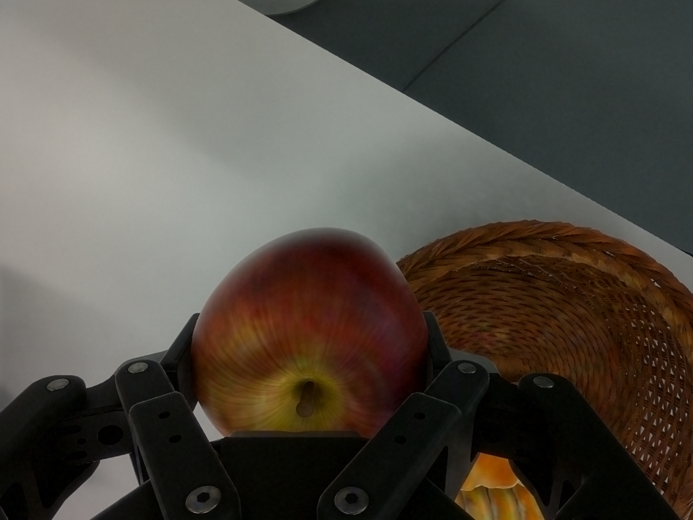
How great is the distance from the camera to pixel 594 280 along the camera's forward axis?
0.926ft

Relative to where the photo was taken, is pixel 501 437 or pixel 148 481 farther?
pixel 501 437

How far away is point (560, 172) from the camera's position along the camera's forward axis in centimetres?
103.4

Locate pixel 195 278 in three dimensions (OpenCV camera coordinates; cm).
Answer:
(-9.7, 1.2, 30.9)

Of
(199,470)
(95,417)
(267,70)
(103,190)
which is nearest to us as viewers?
(199,470)

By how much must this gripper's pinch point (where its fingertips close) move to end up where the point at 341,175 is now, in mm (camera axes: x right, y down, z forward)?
(9, -75, 105)

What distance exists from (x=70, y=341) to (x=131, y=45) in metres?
0.196

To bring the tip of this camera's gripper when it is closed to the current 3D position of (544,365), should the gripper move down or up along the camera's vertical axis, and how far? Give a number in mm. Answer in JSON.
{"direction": "down", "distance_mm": 46}

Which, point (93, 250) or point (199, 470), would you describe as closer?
point (199, 470)

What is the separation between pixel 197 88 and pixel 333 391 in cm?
20.7

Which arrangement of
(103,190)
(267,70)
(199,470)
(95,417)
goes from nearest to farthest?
(199,470)
(95,417)
(267,70)
(103,190)

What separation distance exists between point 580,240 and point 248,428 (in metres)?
0.182

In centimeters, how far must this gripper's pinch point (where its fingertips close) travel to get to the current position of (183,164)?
15.8

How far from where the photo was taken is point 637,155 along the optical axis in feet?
3.347

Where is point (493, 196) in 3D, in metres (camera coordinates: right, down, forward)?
(0.089, -0.038, 0.290)

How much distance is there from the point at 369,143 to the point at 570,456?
215 millimetres

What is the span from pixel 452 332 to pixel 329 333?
0.651 ft

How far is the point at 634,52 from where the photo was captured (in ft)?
3.147

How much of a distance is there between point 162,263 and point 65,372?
110 mm

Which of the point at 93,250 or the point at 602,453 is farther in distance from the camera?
the point at 93,250

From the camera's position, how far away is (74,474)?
0.124 m

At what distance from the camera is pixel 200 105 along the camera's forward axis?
0.276 m

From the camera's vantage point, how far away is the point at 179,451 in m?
0.092

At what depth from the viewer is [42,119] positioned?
0.918 ft

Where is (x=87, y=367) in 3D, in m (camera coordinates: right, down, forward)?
(-0.179, 0.075, 0.330)

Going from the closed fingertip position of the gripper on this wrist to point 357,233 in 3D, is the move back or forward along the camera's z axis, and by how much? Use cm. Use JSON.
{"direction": "back", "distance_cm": 1.9}

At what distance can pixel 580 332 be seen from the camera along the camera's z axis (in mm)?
308
